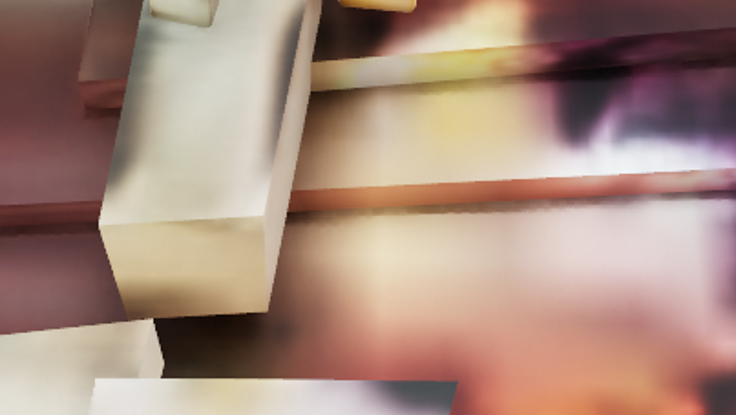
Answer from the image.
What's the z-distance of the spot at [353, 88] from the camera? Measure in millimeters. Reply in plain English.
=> The camera is separated from the spot at [353, 88] by 165 mm.
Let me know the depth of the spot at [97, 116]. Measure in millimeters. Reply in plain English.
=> The camera is separated from the spot at [97, 116] by 162 mm.
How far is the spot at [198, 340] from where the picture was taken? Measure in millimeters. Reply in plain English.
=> The camera is separated from the spot at [198, 340] by 155 mm.
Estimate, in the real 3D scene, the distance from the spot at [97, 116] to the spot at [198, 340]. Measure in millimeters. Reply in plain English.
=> The segment joining the spot at [97, 116] and the spot at [198, 340] has a length of 32 mm.
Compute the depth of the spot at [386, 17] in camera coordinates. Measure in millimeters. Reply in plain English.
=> From the look of it, the spot at [386, 17] is 162 mm from the camera.
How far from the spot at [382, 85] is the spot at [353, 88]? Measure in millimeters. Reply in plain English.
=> The actual distance between the spot at [353, 88] and the spot at [382, 85] is close to 4 mm.
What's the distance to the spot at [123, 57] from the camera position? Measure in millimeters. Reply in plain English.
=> The spot at [123, 57] appears at a camera distance of 158 mm.
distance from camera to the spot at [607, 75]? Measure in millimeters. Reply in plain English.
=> The z-distance from the camera to the spot at [607, 75] is 168 mm.
